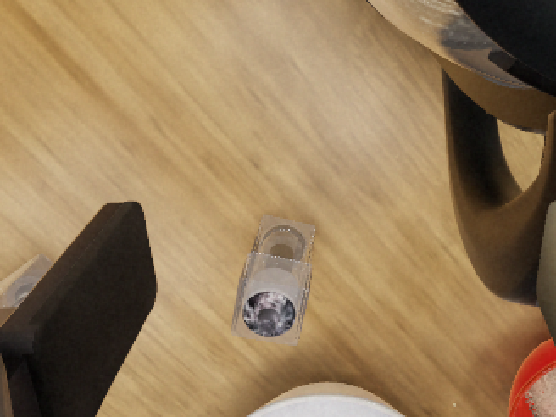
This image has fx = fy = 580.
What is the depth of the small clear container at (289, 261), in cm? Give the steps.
Physical size ≈ 3.7 cm
Opposite edges: (241, 273), (310, 287)
Size in pixels = √((310 - 241)² + (287 - 273)²) = 70 px
Depth = focal length · physical size / size in pixels = 580 · 3.7 / 70 = 30.7 cm
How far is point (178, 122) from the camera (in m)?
0.35
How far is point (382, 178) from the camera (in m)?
0.37
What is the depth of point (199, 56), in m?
0.34
